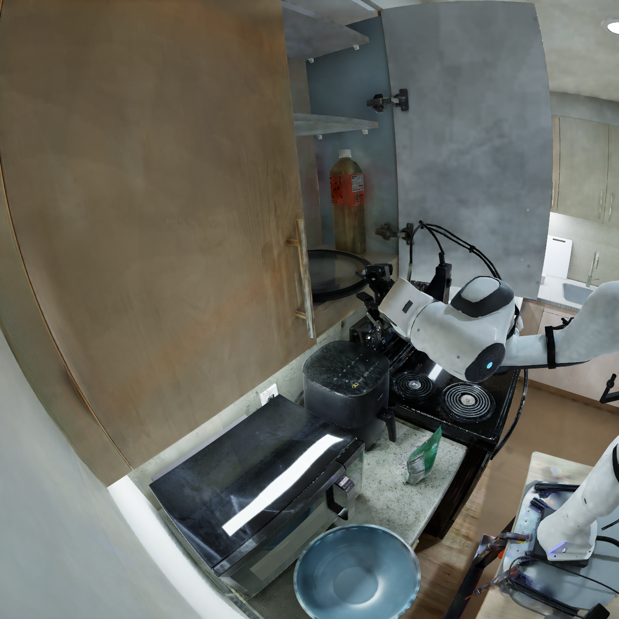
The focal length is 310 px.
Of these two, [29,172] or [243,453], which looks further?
[243,453]

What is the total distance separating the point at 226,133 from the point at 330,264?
0.473 m

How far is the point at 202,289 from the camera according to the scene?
38.3 cm

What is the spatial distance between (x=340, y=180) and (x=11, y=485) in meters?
0.843

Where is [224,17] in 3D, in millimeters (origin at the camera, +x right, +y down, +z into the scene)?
(-114, -392, 272)

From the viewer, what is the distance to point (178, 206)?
1.074 ft

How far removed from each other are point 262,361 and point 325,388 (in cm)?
45.1

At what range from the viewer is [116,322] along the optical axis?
0.302 metres

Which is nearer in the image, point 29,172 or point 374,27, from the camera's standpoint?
point 29,172

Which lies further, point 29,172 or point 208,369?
point 208,369

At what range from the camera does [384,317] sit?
544 mm

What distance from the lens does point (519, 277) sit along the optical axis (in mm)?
662

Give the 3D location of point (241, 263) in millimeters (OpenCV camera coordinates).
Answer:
(-95, -64, 421)

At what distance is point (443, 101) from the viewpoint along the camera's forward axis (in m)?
0.575

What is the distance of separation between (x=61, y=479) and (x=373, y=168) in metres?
0.886

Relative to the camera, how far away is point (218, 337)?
16.58 inches

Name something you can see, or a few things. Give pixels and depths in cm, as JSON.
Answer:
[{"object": "green bag", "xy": [420, 459], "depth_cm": 81.5}, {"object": "oven", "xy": [468, 492], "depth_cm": 101.6}, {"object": "blue bowl", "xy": [340, 572], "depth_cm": 61.7}]

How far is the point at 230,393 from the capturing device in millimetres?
461
